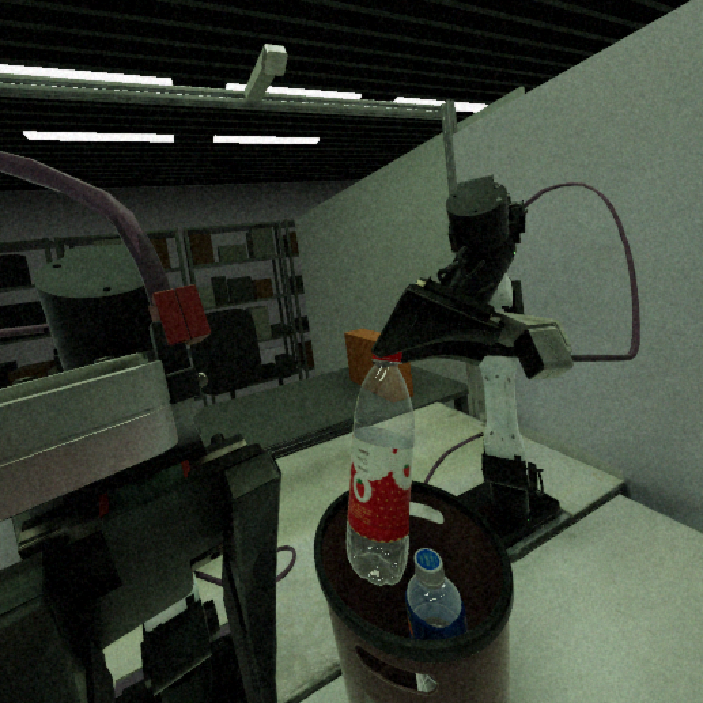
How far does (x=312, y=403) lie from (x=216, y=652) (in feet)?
3.111

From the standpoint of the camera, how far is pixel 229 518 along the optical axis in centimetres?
13.4

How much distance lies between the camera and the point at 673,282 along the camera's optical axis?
0.665 meters

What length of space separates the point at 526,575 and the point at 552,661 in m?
0.120

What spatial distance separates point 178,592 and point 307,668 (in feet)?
1.535

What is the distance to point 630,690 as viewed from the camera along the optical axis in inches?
21.22

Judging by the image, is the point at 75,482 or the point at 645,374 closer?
the point at 75,482

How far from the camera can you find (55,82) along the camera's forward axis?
1.400 ft

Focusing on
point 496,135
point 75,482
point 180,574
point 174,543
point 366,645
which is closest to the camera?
point 75,482

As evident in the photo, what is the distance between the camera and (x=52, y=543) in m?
0.104

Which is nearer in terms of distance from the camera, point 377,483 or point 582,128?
point 377,483

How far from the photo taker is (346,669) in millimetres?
382

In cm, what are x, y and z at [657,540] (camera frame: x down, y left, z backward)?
(30.1, -51.1, -73.8)

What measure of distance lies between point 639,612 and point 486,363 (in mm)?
388

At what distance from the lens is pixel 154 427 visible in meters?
0.079

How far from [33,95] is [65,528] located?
2.773 feet

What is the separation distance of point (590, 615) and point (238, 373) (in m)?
1.932

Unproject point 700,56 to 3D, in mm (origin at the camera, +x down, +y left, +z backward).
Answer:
(-487, -546, -521)

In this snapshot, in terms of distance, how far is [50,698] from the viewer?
101 mm

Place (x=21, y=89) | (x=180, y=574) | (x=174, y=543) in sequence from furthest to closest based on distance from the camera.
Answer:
(x=21, y=89) → (x=180, y=574) → (x=174, y=543)

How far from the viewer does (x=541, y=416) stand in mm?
978

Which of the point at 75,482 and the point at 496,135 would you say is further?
the point at 496,135

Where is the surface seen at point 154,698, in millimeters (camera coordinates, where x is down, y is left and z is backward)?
(442, 276, -473)
